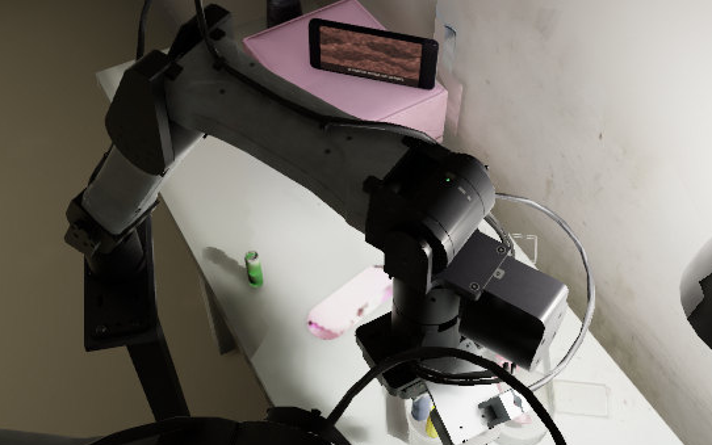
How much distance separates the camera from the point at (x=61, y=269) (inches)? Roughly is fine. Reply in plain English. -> The point at (x=61, y=269) sits about 80 in away.
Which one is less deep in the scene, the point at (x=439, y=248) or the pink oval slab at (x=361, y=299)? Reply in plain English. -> The point at (x=439, y=248) is closest.
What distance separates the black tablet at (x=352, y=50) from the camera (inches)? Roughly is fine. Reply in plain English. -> The black tablet at (x=352, y=50) sits about 43 in away.
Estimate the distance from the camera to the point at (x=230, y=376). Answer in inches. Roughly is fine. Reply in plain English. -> 73 in, roughly.
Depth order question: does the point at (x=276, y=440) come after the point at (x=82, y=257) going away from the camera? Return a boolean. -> false
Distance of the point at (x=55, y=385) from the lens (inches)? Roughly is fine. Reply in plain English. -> Around 73 in.
